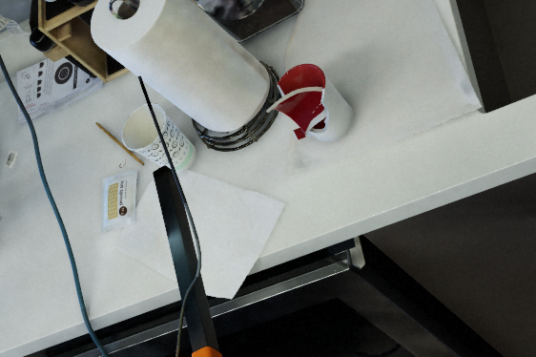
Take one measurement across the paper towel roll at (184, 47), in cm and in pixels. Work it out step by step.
True size ≈ 13.9 cm
Endpoints: (150, 85), (211, 18)
Size in pixels = √((211 − 150)² + (85 − 18)²) = 91 px
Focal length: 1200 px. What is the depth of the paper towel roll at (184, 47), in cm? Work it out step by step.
Distance from the camera = focal length × true size / size in pixels = 1200 × 13.9 / 91 = 183.3 cm
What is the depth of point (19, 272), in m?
2.130
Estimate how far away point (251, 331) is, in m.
1.954
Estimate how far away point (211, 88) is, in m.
1.845
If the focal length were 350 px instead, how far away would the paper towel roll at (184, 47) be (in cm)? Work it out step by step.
Distance from the camera = focal length × true size / size in pixels = 350 × 13.9 / 91 = 53.5 cm
